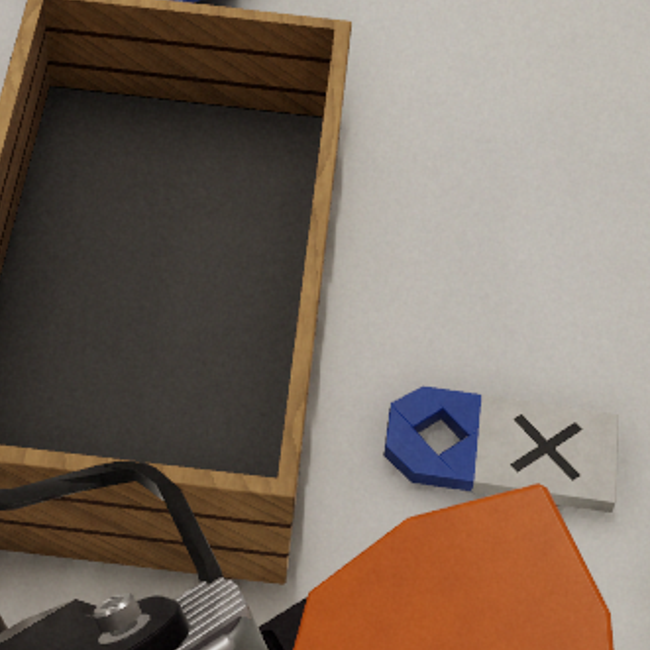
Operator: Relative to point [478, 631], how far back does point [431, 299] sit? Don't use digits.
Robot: Twenty-seven centimetres
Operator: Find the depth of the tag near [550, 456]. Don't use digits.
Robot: Forty-two centimetres
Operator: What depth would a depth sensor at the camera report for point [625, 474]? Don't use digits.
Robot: Forty-three centimetres
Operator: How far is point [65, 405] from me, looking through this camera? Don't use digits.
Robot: Forty-two centimetres
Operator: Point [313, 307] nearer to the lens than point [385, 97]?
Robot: Yes
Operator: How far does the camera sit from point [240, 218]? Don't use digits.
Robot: Forty-six centimetres
